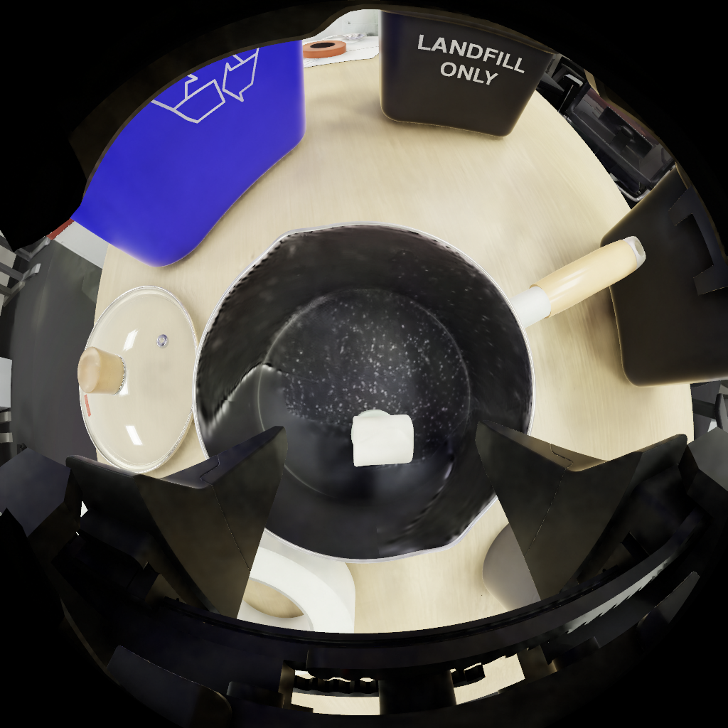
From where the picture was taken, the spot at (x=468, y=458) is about 16.2 cm away.
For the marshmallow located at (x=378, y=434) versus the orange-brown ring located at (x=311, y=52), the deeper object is the orange-brown ring.
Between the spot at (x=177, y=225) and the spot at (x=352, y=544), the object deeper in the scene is the spot at (x=177, y=225).
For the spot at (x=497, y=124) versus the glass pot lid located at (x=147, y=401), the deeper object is the spot at (x=497, y=124).
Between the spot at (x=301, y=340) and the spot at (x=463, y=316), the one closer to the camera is the spot at (x=463, y=316).
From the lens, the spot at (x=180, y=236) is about 18.1 cm away.
